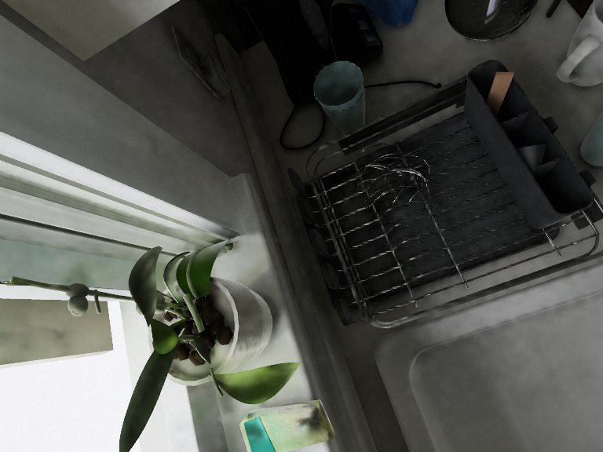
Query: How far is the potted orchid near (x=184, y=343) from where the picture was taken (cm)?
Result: 33.3 centimeters, roughly.
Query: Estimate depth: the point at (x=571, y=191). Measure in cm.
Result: Depth: 46.6 centimeters.
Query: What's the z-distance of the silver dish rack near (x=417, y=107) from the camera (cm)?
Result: 58.5 centimeters.
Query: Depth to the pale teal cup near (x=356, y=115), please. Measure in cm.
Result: About 63.0 centimeters from the camera.
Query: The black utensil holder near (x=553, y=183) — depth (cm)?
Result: Looks like 50.1 centimeters.
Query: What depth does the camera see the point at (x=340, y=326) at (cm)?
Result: 63.9 centimeters from the camera.
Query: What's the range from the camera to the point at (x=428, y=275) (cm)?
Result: Somewhere near 60.7 centimeters.
